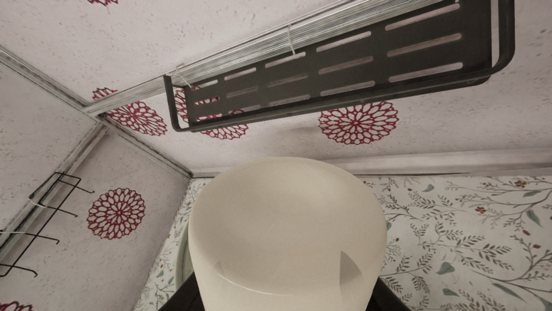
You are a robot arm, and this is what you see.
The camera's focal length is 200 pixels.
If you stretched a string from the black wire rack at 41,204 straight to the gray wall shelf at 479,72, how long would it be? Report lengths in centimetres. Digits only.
87.4

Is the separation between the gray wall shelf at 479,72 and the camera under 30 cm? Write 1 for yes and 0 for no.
1

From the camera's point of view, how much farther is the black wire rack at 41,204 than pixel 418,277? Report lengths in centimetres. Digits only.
11.1

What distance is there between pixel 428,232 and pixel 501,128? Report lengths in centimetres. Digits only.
24.9

